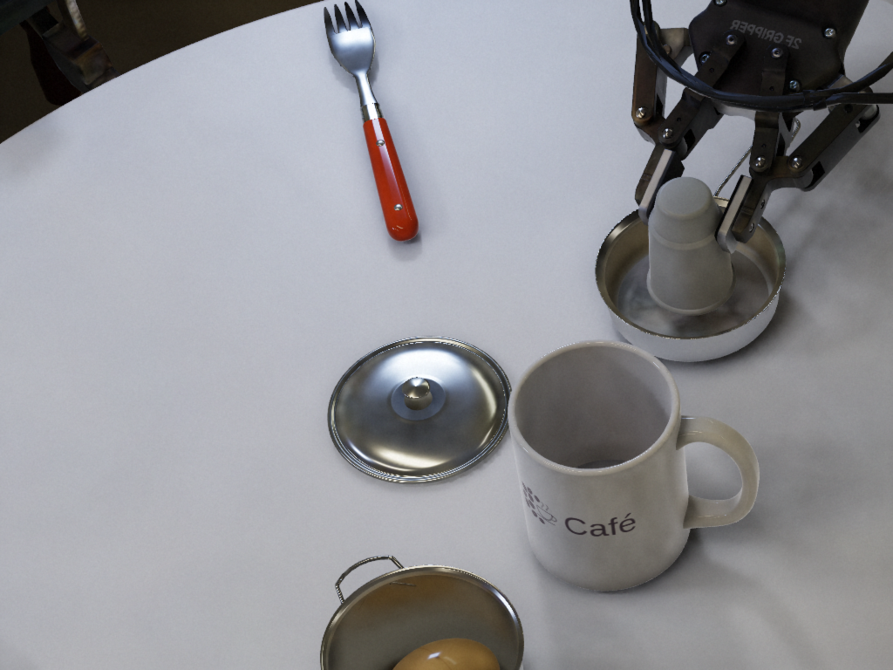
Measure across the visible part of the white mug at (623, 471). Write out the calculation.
Real span ~ 12.1 cm
Edge pixels: (544, 354), (679, 554)
Span in pixels = sqrt((679 - 544)**2 + (554 - 354)**2) = 241 px
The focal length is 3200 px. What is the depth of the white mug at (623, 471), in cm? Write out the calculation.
Distance = focal length * real span / span in pixels = 3200 * 12.1 / 241 = 160.7 cm
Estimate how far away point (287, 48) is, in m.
1.833
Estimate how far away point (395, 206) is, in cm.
172.8
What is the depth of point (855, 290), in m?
1.670
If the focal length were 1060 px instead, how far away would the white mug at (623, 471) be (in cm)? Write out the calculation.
Distance = focal length * real span / span in pixels = 1060 * 12.1 / 241 = 53.2 cm
